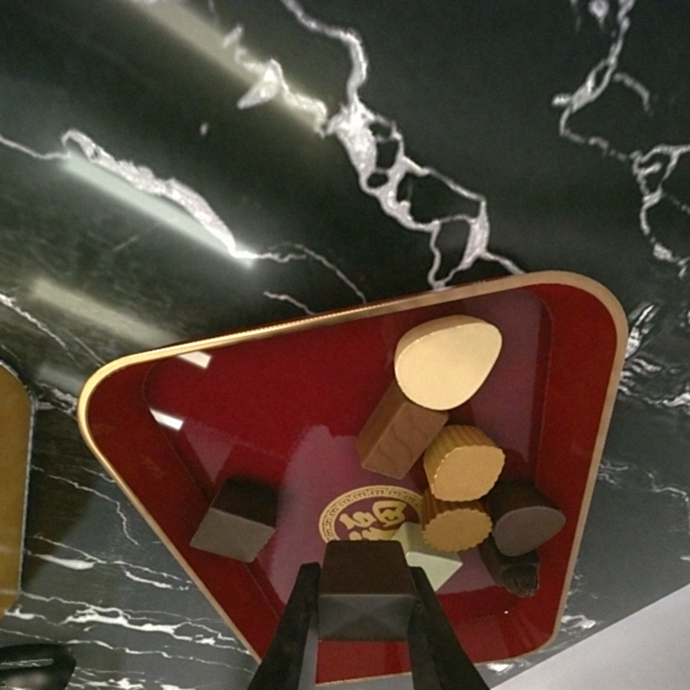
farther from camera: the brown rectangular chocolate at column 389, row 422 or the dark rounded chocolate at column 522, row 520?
That's the dark rounded chocolate.

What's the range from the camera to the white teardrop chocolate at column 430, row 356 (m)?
The camera is 0.094 m from the white teardrop chocolate at column 430, row 356.

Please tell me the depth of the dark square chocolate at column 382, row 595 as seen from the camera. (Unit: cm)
Roughly 8.4 cm from the viewpoint.

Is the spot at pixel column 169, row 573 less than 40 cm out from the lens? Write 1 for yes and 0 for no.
1

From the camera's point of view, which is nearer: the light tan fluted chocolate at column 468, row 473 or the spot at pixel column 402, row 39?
The spot at pixel column 402, row 39 is closer to the camera.

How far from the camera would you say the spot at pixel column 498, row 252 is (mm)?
Close to 99 mm.

